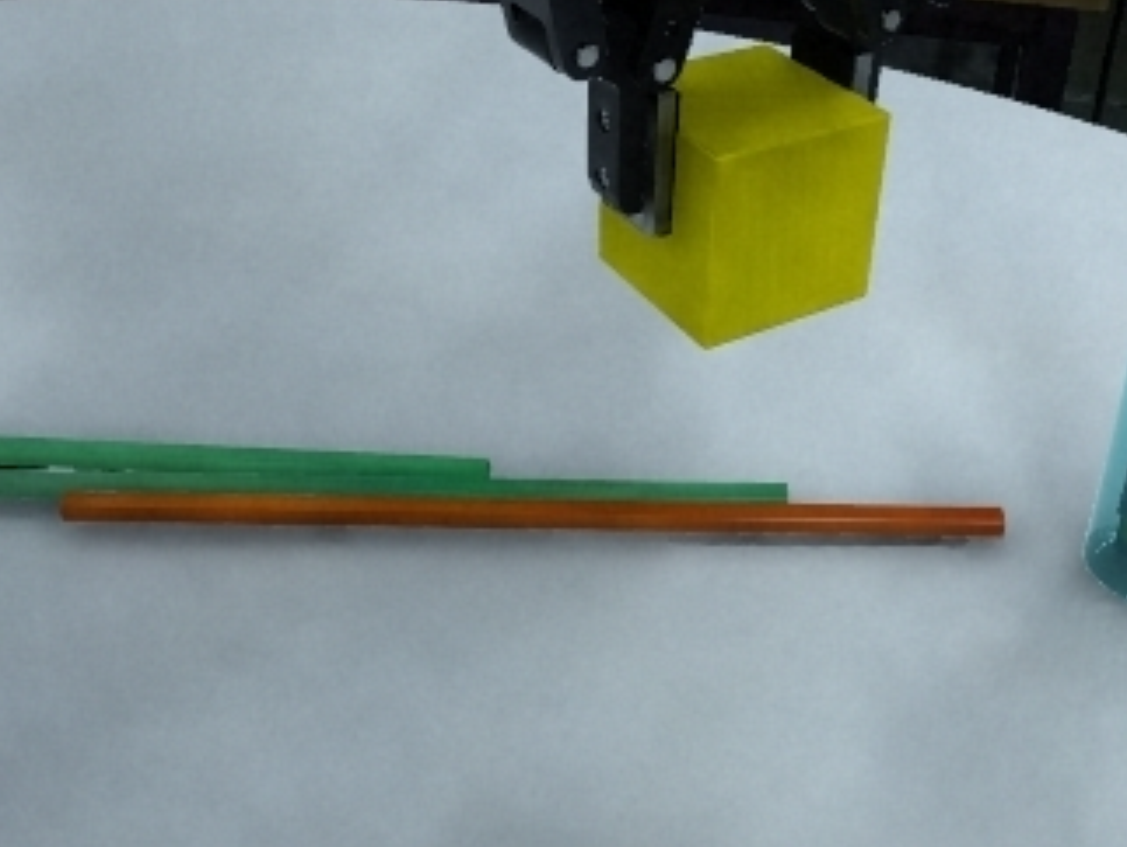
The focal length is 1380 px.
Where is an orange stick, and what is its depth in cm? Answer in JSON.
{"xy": [810, 516], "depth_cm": 35.8}
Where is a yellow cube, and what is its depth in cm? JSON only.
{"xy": [757, 229], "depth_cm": 30.9}
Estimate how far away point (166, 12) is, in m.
0.660
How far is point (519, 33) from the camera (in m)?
0.289
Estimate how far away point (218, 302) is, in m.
0.452
